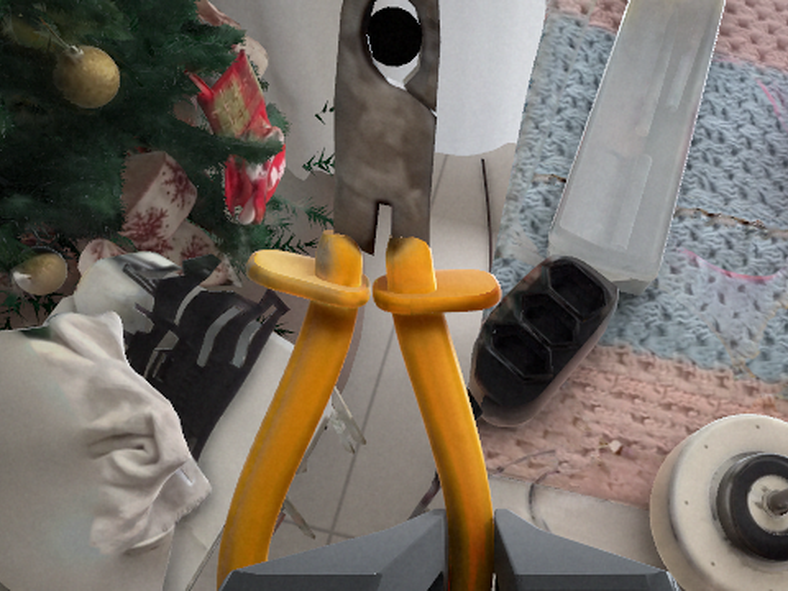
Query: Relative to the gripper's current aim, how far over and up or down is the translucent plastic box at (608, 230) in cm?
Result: The sideways and vertical offset from the gripper's axis to the translucent plastic box at (608, 230) is 6.0 cm right and 1.3 cm up.
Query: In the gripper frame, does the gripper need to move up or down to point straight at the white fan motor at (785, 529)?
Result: In the gripper frame, pointing straight at the white fan motor at (785, 529) requires the gripper to move down.
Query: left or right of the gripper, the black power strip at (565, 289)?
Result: To grasp the black power strip at (565, 289), the jaws have to slide right.
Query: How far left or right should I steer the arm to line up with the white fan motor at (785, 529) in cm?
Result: Measured sideways from the fingers, the position of the white fan motor at (785, 529) is 12.8 cm right.
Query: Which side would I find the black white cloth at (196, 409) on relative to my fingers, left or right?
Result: With the gripper as reference, the black white cloth at (196, 409) sits to the left.
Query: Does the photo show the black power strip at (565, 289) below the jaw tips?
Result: No.
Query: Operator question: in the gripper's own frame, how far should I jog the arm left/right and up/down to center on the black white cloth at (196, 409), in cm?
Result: Aligning the claw with the black white cloth at (196, 409) in the end effector's frame takes 16.9 cm left and 9.3 cm down.
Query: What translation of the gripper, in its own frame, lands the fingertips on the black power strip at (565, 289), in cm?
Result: The TCP reaches the black power strip at (565, 289) after a tool-frame translation of 3.8 cm right, 1.6 cm down and 28.5 cm forward.
